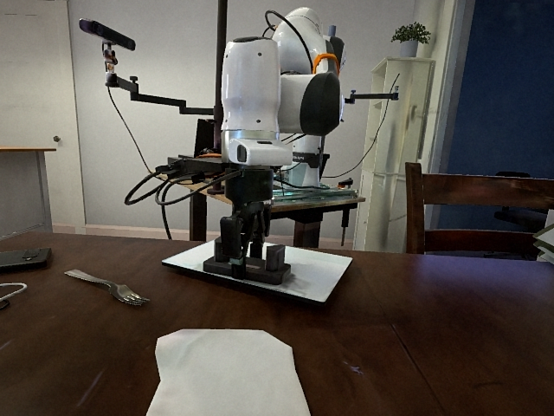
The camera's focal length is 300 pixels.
How far back is the wooden chair at x=516, y=242 relative to the white board at x=302, y=282, as seen by the camera, in centimetres? No need to be exact.
28 cm
Can you estimate how far the black rectangular slab at x=10, y=263 is from the white board at x=302, y=282, in centimetres? No need to be exact.
48 cm
quick q: the black rectangular slab at x=10, y=263 under 40 cm from the cam? Write 1 for yes and 0 for no.
0
